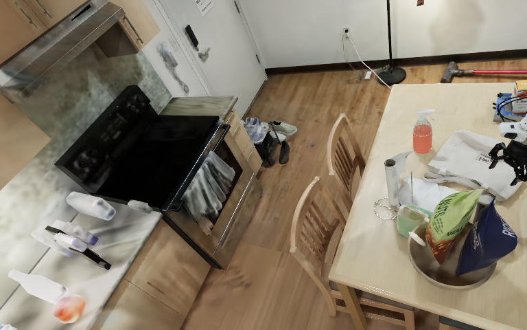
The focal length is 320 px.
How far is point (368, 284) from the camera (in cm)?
129.5
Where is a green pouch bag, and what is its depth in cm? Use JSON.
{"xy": [441, 232], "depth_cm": 111.6}
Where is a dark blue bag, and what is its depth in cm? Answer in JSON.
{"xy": [489, 245], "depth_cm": 101.1}
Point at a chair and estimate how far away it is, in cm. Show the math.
Location: (297, 222)
Edge pixels: (315, 176), (320, 289)
Span in the image = sqrt((320 - 315)^2 + (289 - 176)^2) = 113 px
Physical span ≈ 55.9 cm
Distance = focal length * physical span / span in the image = 320 * 55.9 / 113 = 158.3 cm
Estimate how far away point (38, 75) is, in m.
1.468
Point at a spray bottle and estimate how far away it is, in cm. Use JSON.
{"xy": [420, 130], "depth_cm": 151.0}
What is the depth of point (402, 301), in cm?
122.4
